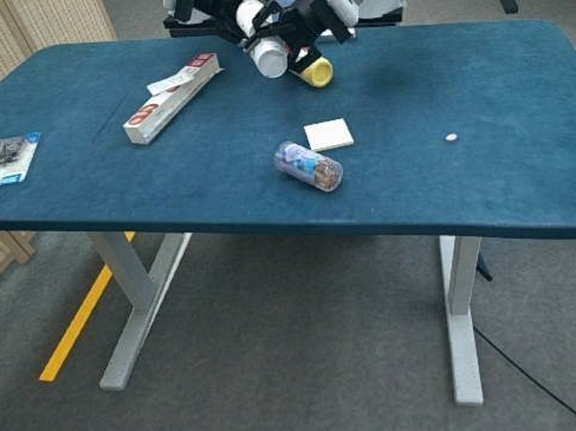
From the camera's point of view, is the point at (x=196, y=34) more than 1.8 meters away? Return a boolean.
False
What's the depth to the point at (x=473, y=87)? Round it.
0.96 meters.
I need to know: is the point at (x=315, y=71) nearer the camera than the clear jar at pixel (x=329, y=171) is? Return a boolean.
False
Where along the depth axis is the point at (x=77, y=131), counting from the camera? Round it.
1.06 meters.
Say the depth of the white paper cup at pixel (x=272, y=65). Round it.
0.87 meters.
